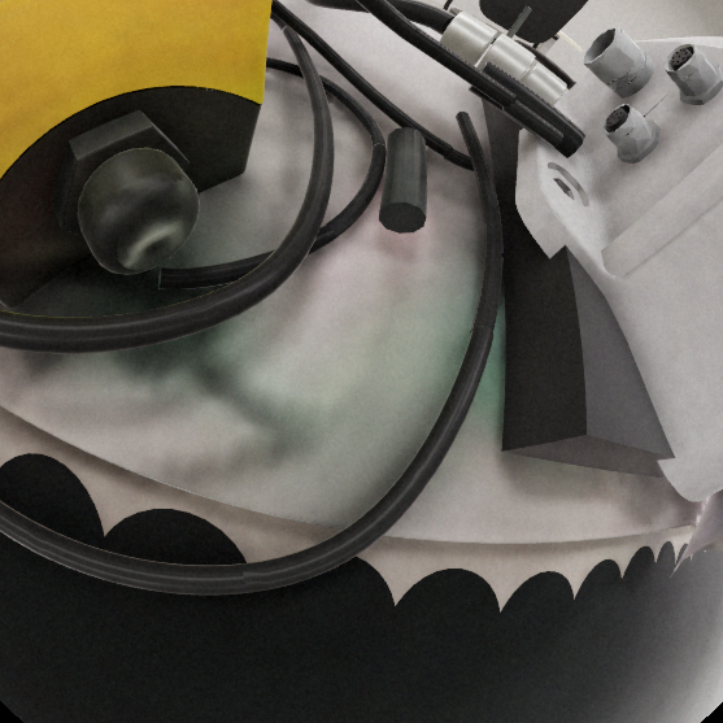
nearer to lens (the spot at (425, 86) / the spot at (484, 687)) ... The spot at (484, 687).
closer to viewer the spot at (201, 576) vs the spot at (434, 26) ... The spot at (201, 576).
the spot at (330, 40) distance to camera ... 123 millimeters.
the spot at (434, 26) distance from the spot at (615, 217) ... 102 millimeters.
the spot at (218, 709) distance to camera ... 49 millimeters.
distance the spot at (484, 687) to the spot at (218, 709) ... 75 millimeters.
